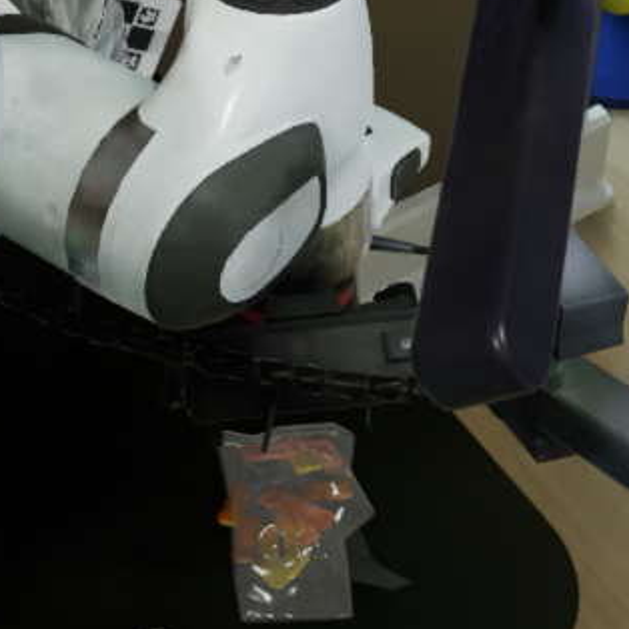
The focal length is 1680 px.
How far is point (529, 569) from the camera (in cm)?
100.9
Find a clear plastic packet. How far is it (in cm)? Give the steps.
Position in the image: (321, 549)
Edge pixels: (230, 537), (370, 505)
Span in the image = √((370 − 230)² + (537 − 505)²) = 144 px
True span ≈ 8.8 cm
Distance from the camera = focal length × true span ÷ span in the image = 1680 × 8.8 ÷ 144 = 102.7 cm
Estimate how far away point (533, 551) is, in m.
1.02
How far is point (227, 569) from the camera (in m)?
1.03
